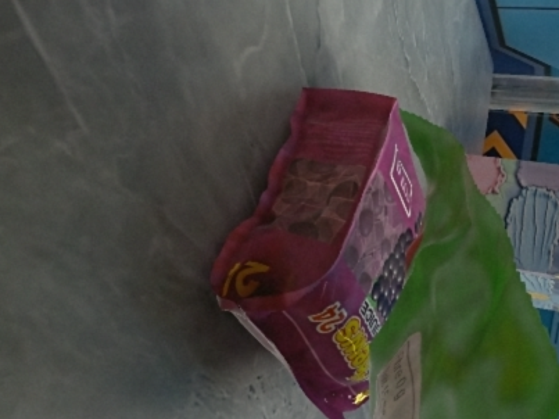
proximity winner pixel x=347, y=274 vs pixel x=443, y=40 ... Pixel x=347, y=274
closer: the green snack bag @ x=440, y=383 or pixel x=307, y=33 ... The green snack bag @ x=440, y=383
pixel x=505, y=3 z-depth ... 62 centimetres
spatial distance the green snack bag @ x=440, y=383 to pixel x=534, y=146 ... 80 centimetres
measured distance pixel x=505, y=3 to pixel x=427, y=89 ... 24 centimetres
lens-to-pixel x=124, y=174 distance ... 22 centimetres
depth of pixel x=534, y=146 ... 77 centimetres
